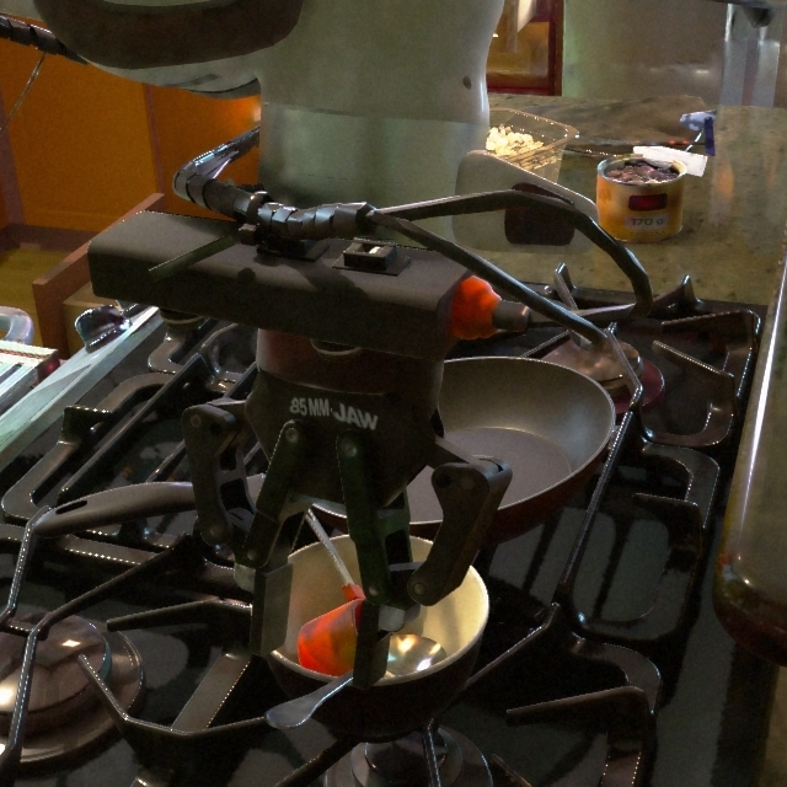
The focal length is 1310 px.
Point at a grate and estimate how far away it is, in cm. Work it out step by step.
Position in the image: (669, 595)
Endpoints: (584, 517), (701, 559)
Size in the image = sqrt((701 - 584)**2 + (559 - 517)**2) = 124 px
Actual size ~ 7.6 cm
Distance = focal length * actual size / size in the image = 1310 * 7.6 / 124 = 80.3 cm
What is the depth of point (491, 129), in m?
1.44
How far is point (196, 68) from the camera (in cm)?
48.8
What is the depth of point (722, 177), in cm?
140.1
